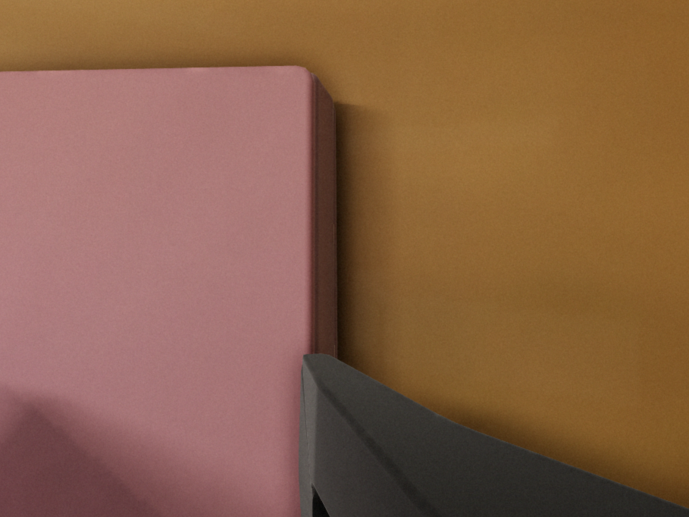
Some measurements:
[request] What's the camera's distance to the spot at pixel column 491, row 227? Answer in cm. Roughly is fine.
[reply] 12
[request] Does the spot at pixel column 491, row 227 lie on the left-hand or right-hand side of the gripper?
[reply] right
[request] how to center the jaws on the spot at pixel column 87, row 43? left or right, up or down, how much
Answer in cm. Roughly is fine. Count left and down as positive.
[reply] 1, -3
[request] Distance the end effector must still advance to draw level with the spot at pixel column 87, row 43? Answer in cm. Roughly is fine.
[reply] 5
